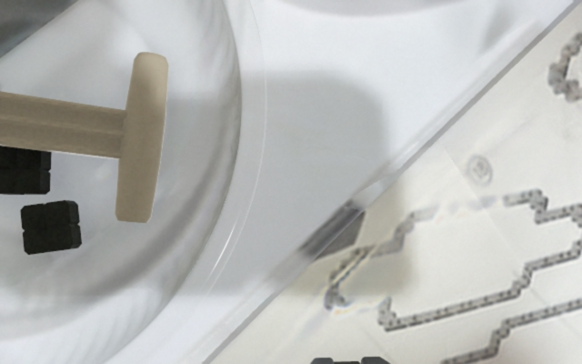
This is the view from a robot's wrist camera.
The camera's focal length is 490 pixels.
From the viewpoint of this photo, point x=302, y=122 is 17 centimeters away.
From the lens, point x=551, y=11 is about 17 centimeters away.
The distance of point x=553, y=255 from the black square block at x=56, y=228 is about 16 centimeters.
